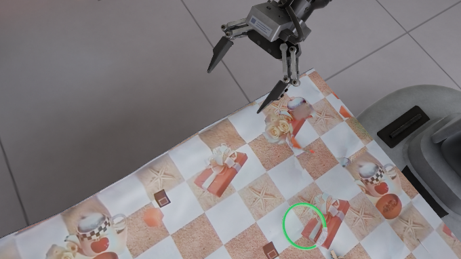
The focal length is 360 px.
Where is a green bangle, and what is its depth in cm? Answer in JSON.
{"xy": [324, 236], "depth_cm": 62.1}
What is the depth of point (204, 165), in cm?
66.6
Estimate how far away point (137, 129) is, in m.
1.234
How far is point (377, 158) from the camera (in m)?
0.715
